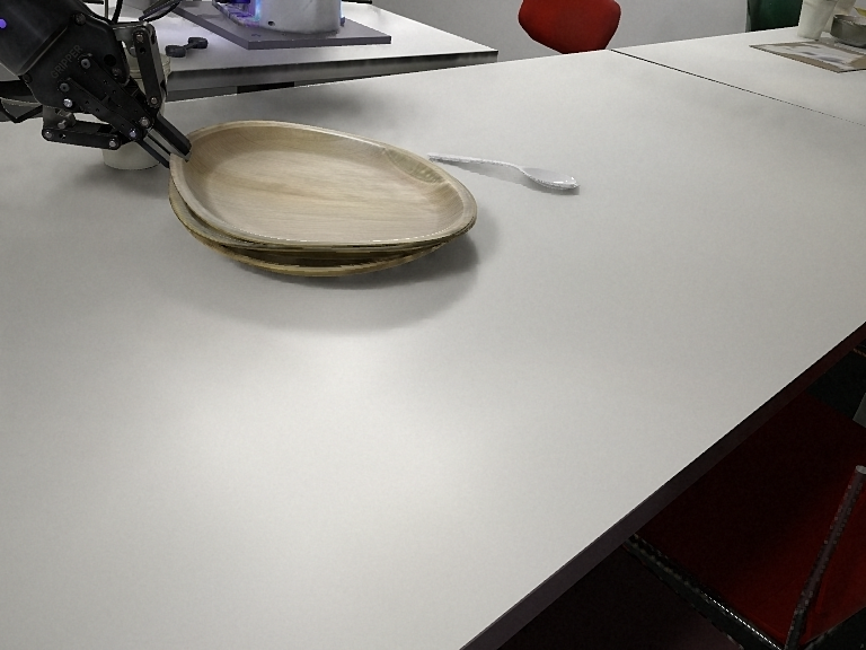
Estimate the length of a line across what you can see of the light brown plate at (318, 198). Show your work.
Real size ≈ 25.4 cm
Opposite edges: (170, 172), (473, 203)
Size in pixels = √((473 − 170)² + (203 − 172)²) = 305 px
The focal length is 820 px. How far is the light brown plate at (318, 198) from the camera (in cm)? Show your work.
Depth = focal length × real size ÷ size in pixels = 820 × 25.4 ÷ 305 = 68.3 cm
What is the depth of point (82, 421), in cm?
46.1
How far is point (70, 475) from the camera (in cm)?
42.4
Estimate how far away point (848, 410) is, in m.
1.956
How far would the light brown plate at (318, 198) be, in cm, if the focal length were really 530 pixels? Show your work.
Depth = focal length × real size ÷ size in pixels = 530 × 25.4 ÷ 305 = 44.1 cm
